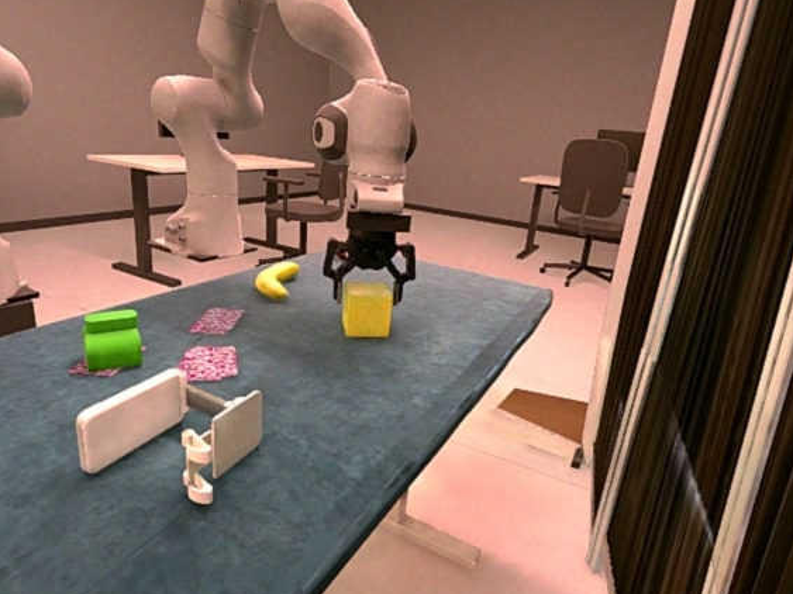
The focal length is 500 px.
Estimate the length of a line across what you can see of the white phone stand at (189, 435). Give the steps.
Actual size ≈ 14.9 cm
Endpoints: (87, 408), (249, 452)
Size in pixels = sqrt((249 - 87)^2 + (452 - 408)^2) = 168 px
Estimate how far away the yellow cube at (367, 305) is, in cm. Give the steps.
Actual size ≈ 8.9 cm
Endpoints: (365, 336), (369, 283)
Size in pixels = sqrt((369 - 365)^2 + (336 - 283)^2) = 53 px
Depth = focal length * actual size / size in pixels = 500 * 8.9 / 53 = 84.0 cm
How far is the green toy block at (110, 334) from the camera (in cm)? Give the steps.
Actual size ≈ 7.6 cm
Endpoints: (108, 312), (115, 368)
Size in pixels = sqrt((115 - 108)^2 + (368 - 312)^2) = 56 px
Depth = focal length * actual size / size in pixels = 500 * 7.6 / 56 = 67.9 cm
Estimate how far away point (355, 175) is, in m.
0.720
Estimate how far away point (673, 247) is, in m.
1.064
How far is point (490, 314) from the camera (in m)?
0.951
